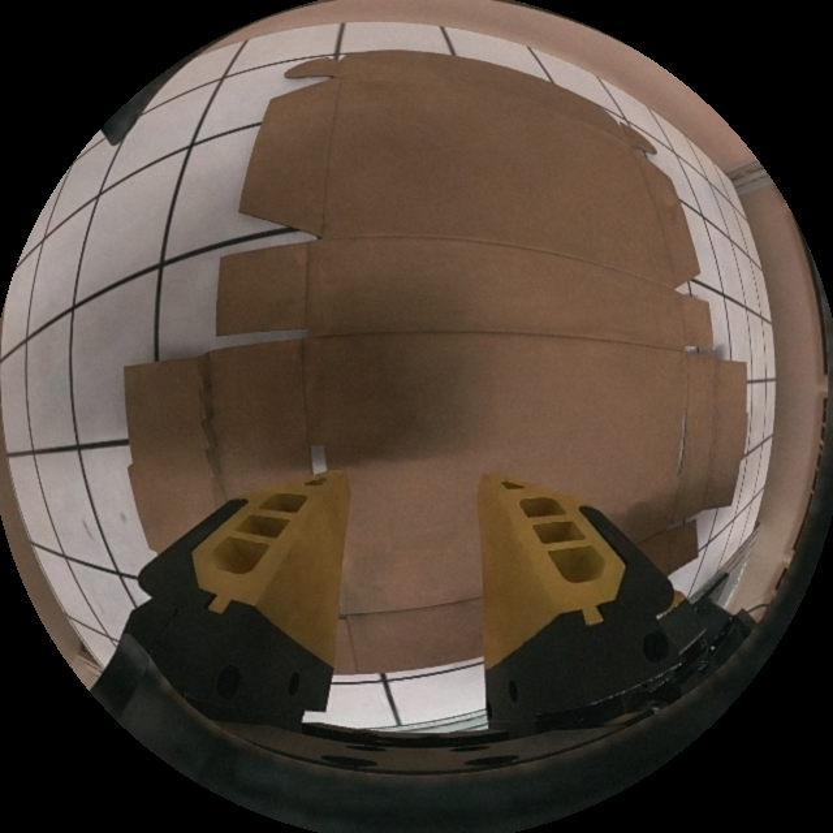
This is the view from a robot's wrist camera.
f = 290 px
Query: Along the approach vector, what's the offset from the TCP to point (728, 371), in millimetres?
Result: 94 millimetres.
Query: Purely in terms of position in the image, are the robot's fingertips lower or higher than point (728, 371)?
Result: Lower.
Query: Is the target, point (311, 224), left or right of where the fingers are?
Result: Left.
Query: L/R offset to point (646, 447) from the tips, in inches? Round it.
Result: 7 inches to the right.
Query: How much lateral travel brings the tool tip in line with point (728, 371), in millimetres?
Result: 295 millimetres to the right.
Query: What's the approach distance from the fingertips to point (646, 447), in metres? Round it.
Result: 0.06 metres.
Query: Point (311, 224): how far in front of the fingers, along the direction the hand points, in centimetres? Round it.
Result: 8 centimetres.
